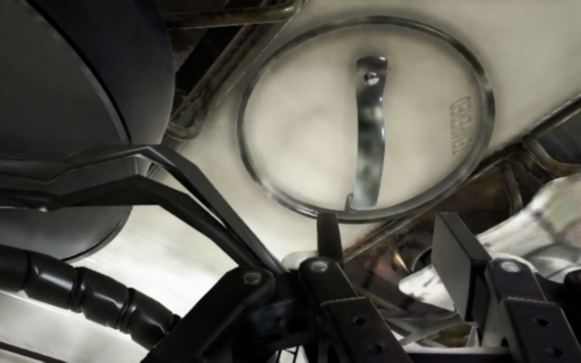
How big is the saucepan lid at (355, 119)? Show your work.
Physical size: about 16.2 cm
Opposite edges: (236, 119), (494, 119)
Size in the image = 494 - 236 = 258 px
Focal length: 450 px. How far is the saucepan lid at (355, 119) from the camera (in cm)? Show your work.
Depth = focal length * physical size / size in the image = 450 * 16.2 / 258 = 28.3 cm
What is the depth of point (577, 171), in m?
0.271
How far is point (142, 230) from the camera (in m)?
0.374
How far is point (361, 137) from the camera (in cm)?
24.7
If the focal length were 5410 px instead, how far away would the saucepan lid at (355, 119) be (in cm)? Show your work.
Depth = focal length * physical size / size in the image = 5410 * 16.2 / 258 = 339.7 cm
